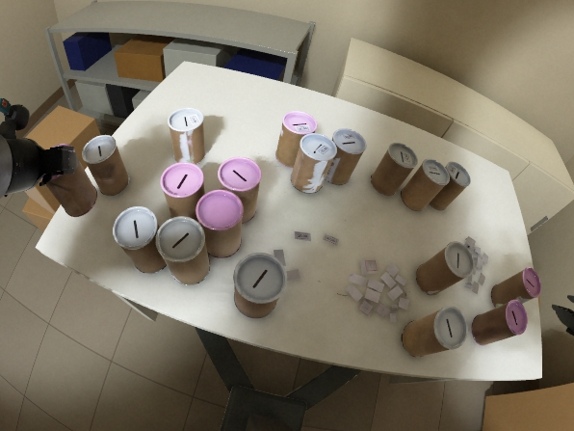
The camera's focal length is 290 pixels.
**distance camera the lidded tube @ (390, 175)
A. 12 inches
B. 44 inches
C. 84 inches
D. 23 inches**
D

**If I'm looking through this camera, how far away is the pink lid tube @ (485, 333)?
A. 64 inches
B. 122 inches
C. 34 inches
D. 18 inches**
D

**Please determine how far apart the brown tube @ (188, 269) and the lidded tube @ (390, 175) are.
A. 12 inches
B. 17 inches**
B

**Distance from the pink lid tube @ (485, 333) to the point at (319, 353)?
A. 14 inches
B. 27 inches**
A

**Does the camera see the brown tube @ (188, 269) from a shorter distance than the point at (301, 382)?
A. No
B. Yes**
B

